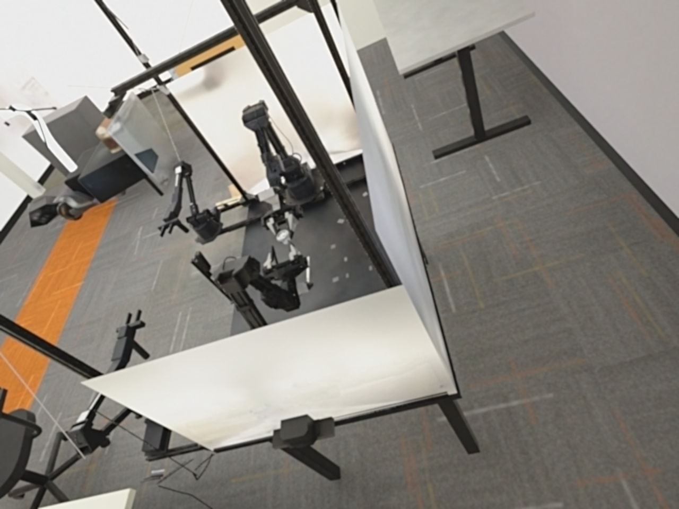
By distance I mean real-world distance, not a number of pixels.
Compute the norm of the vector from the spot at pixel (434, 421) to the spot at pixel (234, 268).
1.23 m
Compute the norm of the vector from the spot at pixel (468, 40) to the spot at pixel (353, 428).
2.10 m
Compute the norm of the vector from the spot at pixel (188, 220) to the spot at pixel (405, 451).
1.40 m
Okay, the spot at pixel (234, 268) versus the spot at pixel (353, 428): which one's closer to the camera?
the spot at pixel (234, 268)
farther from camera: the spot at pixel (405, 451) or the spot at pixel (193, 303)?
the spot at pixel (193, 303)
